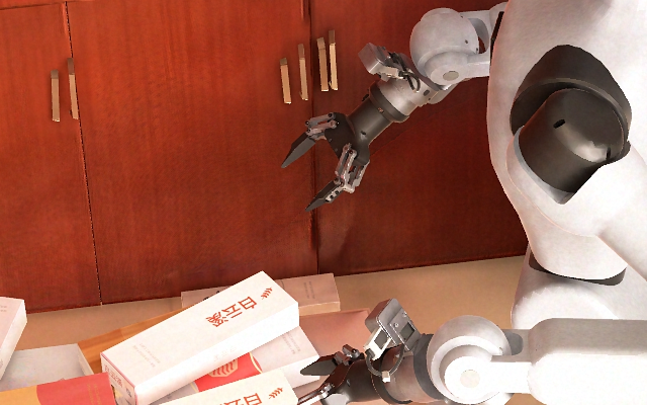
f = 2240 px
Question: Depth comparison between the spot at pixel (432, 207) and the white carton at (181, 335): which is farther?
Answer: the spot at pixel (432, 207)

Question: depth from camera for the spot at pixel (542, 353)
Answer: 2.43 metres

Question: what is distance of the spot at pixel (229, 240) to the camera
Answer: 3.99 metres

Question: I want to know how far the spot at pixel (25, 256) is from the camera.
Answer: 3.95 metres

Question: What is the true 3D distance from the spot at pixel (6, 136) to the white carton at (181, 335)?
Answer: 0.73 metres

